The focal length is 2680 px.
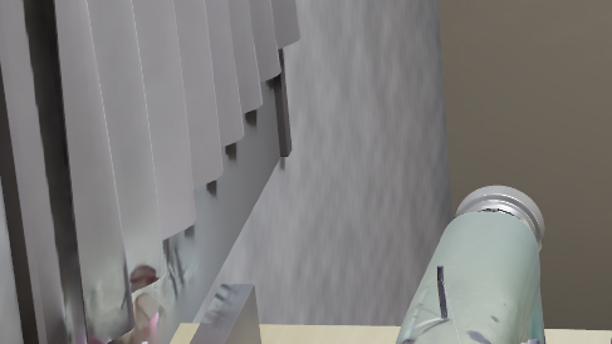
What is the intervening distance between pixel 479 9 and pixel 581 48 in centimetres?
17.2

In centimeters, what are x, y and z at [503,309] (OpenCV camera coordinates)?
(16.5, 11.5, 223.7)

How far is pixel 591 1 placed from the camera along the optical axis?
419.3 cm

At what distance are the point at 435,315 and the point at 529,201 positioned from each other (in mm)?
265

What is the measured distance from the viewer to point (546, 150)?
431.0cm

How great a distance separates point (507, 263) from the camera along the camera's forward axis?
2300 mm

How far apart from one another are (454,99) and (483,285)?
81.48 inches

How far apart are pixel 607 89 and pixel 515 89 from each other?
0.482ft

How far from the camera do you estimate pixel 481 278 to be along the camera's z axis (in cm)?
226.2

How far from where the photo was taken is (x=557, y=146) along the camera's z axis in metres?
4.303

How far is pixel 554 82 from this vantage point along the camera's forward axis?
426.0 centimetres

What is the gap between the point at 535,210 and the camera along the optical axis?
7.979 feet

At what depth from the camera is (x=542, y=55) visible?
424.6 cm

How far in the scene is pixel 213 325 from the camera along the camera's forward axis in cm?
256.6

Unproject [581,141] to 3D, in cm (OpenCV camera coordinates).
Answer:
(44.1, -5.0, 429.1)

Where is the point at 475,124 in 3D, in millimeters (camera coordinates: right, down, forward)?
(273, -76, 4317)
